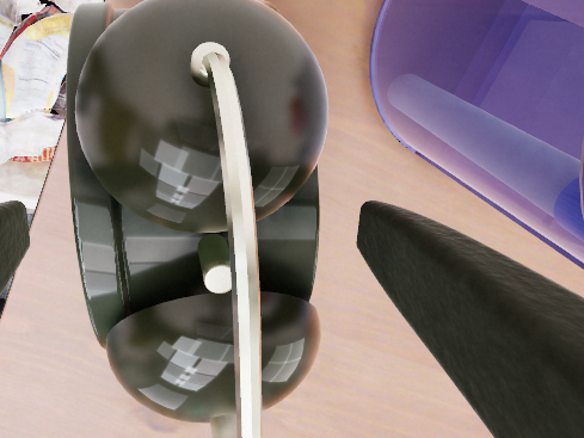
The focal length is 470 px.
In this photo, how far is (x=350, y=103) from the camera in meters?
0.191

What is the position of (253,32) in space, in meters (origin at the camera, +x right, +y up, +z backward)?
(-0.007, 0.032, -0.077)

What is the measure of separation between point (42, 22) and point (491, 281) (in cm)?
54.4

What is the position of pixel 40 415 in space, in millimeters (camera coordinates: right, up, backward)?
(-127, -97, -230)

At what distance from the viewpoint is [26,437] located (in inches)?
9.23

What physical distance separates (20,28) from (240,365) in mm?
583

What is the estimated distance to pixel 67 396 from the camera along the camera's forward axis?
0.228 meters

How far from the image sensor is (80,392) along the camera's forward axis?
0.228 metres

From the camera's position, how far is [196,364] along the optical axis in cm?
9.1

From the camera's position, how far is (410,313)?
0.101 m

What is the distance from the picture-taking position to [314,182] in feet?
0.326

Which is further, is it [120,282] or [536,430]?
[120,282]

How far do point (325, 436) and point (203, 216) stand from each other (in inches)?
8.57

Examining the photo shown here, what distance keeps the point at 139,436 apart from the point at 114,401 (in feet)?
0.082

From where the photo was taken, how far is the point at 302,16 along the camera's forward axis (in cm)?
17.2
